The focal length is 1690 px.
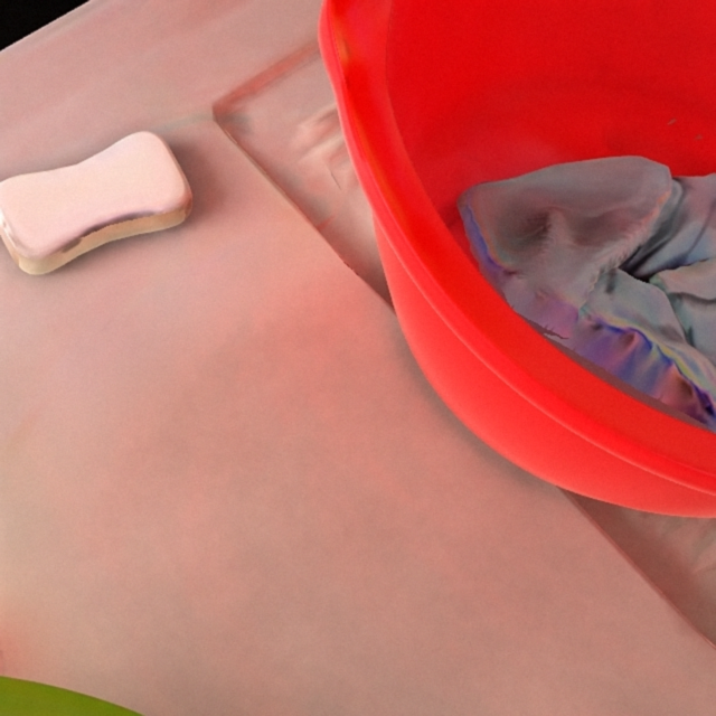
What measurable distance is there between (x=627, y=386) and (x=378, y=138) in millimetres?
193

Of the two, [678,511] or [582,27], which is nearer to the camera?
[678,511]

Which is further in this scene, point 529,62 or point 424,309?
point 529,62

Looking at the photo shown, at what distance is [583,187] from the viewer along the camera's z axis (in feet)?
2.73

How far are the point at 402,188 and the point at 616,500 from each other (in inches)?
7.11

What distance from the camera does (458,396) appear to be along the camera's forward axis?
73.2cm

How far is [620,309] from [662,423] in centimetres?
14.6

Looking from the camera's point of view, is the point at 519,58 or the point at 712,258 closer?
the point at 712,258

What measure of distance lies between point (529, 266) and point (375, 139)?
0.498 feet

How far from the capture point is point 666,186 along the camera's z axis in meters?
0.83

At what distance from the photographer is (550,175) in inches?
33.22

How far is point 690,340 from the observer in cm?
78.0

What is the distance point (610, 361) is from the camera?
2.526 feet

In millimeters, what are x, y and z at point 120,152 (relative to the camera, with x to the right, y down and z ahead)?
(-113, -97, 799)

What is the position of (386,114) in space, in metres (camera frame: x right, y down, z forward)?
(0.011, -0.095, 0.660)

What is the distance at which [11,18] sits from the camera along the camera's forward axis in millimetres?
1487

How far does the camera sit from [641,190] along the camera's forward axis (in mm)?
828
